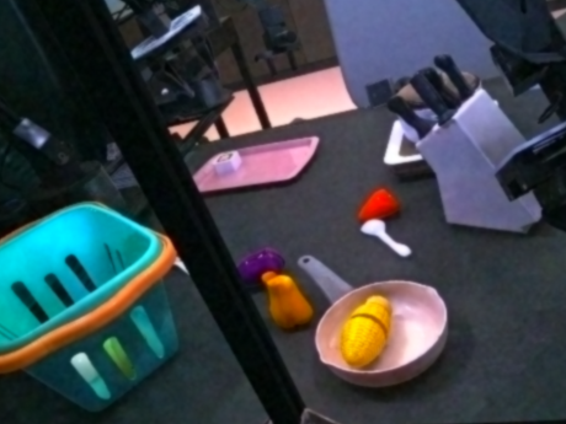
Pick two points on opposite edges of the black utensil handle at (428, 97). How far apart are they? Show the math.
True size ~ 5.5 cm
Endpoints: (411, 79), (448, 119)
Size in pixels = sqrt((448 - 411)**2 + (119 - 79)**2) = 54 px
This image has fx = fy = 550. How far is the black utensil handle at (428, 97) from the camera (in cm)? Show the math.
Distance from the camera = focal length * true size / size in pixels = 550 * 5.5 / 54 = 56.0 cm
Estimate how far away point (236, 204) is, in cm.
84.4
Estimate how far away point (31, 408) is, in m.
0.580
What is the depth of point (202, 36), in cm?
93.2
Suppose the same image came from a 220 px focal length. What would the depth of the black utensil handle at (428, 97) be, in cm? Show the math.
Distance from the camera = focal length * true size / size in pixels = 220 * 5.5 / 54 = 22.4 cm
